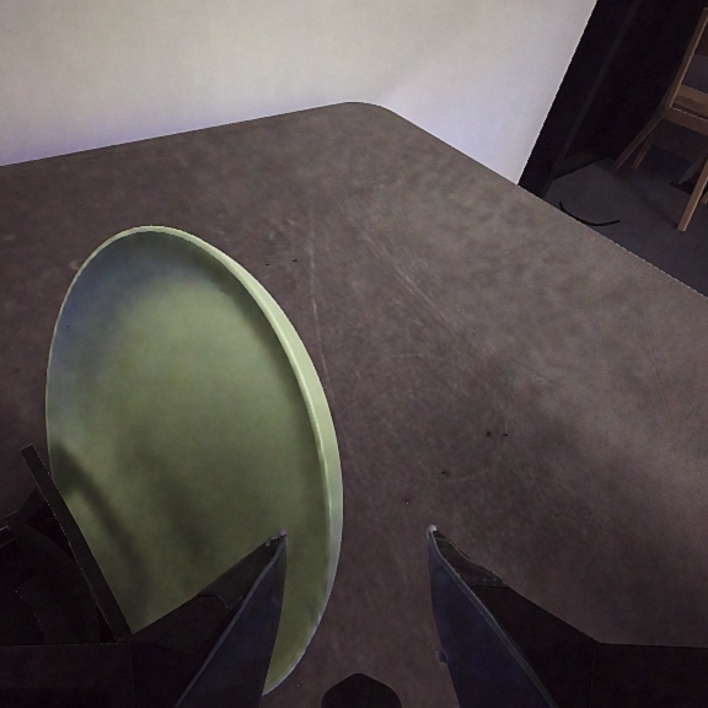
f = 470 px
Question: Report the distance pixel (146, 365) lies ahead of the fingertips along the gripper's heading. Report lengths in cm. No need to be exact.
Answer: 11 cm

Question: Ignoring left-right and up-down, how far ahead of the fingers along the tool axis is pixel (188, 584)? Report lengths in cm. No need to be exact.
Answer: 9 cm

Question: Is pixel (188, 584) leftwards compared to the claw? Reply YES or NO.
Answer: YES

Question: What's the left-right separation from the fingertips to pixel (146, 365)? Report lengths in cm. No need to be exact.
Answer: Left by 10 cm

